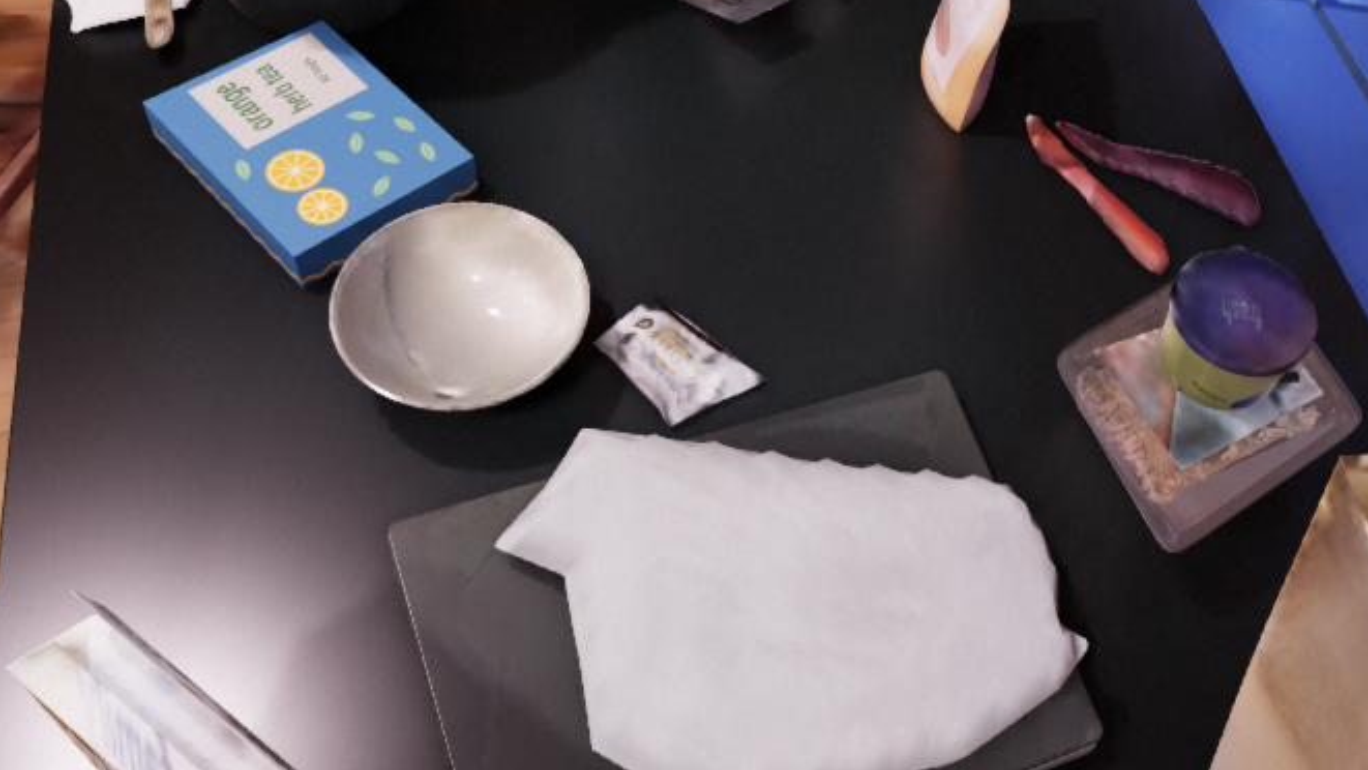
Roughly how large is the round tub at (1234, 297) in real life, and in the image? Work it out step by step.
Real size ≈ 9.3 cm
Endpoints: (1180, 271), (1305, 354)
Apparent size = √((1305 − 1180)² + (354 − 271)²) = 150 px
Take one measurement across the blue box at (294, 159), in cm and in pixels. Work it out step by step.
Real size ≈ 15.4 cm
Endpoints: (234, 219), (382, 75)
Apparent size = √((382 − 234)² + (219 − 75)²) = 206 px
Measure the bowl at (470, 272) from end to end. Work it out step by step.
Real size ≈ 17.0 cm
Endpoints: (329, 307), (589, 307)
Apparent size = 589 − 329 = 260 px
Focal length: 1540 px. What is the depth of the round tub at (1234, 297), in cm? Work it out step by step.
Depth = focal length × real size ÷ apparent size = 1540 × 9.3 ÷ 150 = 95.5 cm
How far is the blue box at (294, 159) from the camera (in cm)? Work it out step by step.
Depth = focal length × real size ÷ apparent size = 1540 × 15.4 ÷ 206 = 115.1 cm
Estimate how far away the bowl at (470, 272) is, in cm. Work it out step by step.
Depth = focal length × real size ÷ apparent size = 1540 × 17.0 ÷ 260 = 100.7 cm
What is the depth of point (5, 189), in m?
1.888
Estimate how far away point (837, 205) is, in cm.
117.5
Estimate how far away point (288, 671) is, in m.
0.919
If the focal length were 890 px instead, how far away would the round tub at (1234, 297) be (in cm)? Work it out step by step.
Depth = focal length × real size ÷ apparent size = 890 × 9.3 ÷ 150 = 55.2 cm
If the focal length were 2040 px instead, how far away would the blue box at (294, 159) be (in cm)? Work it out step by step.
Depth = focal length × real size ÷ apparent size = 2040 × 15.4 ÷ 206 = 152.5 cm
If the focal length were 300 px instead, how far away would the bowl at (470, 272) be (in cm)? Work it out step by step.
Depth = focal length × real size ÷ apparent size = 300 × 17.0 ÷ 260 = 19.6 cm
